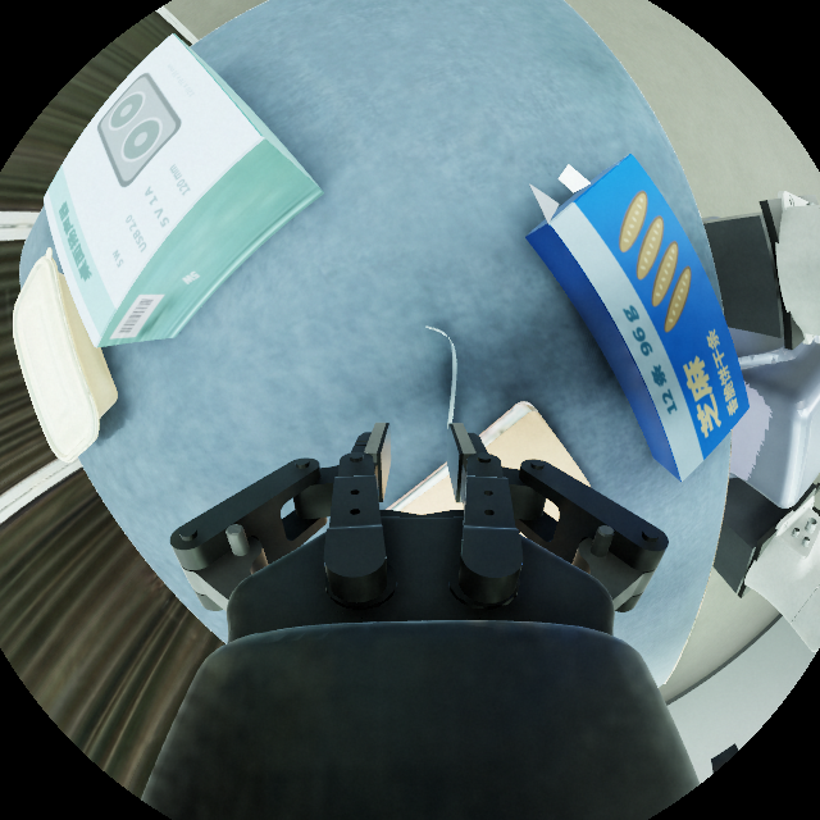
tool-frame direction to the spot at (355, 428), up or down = down
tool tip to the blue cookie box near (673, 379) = 17.1 cm
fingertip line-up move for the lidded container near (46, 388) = left: 35.1 cm / up: 3.0 cm
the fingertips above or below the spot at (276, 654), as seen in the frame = above
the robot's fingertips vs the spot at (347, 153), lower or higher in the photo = lower
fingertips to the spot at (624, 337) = 13.5 cm
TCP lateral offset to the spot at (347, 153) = left: 4.7 cm
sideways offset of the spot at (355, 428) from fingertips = left: 4.4 cm
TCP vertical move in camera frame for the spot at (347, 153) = up
